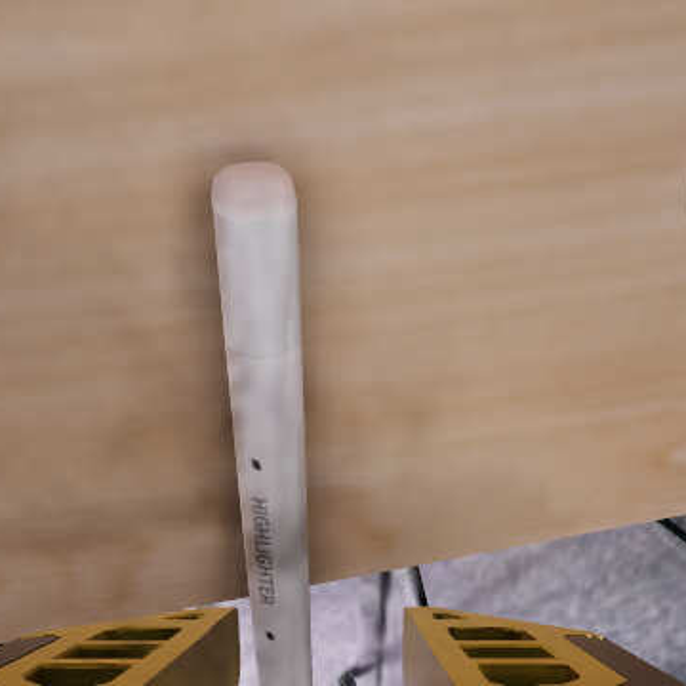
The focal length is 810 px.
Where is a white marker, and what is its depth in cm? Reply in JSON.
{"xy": [277, 513], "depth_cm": 14.7}
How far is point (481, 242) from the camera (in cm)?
13.9
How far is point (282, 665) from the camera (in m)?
0.172
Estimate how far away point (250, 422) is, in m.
0.135
